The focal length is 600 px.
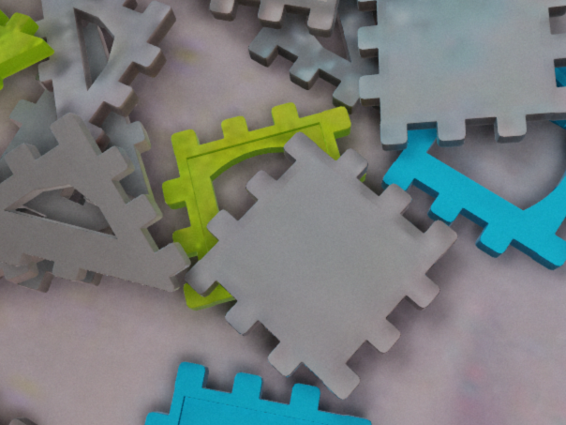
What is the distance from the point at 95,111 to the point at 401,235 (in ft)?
0.281

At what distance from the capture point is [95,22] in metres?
0.175

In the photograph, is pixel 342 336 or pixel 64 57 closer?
pixel 342 336

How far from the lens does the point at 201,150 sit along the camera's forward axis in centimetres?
16.5

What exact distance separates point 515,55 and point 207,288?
0.098 metres

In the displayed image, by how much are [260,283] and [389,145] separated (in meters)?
0.049

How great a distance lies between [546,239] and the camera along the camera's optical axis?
151mm

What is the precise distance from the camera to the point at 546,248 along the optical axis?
0.494 feet

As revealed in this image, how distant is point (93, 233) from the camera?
147 millimetres

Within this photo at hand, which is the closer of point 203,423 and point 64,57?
point 203,423

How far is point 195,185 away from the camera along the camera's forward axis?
16.3 cm

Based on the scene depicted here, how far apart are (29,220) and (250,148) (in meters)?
0.060

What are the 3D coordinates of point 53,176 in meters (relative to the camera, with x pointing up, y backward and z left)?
(0.009, -0.148, 0.057)

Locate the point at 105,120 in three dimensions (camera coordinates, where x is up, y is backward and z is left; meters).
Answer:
(0.025, -0.164, 0.048)

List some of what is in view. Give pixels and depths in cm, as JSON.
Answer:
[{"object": "lime green triangle tile", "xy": [3, 60], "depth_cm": 16.6}, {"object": "grey solid tile", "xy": [469, 25], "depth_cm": 15.9}]

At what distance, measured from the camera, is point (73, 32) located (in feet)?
0.560

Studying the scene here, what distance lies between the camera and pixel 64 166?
0.148 metres
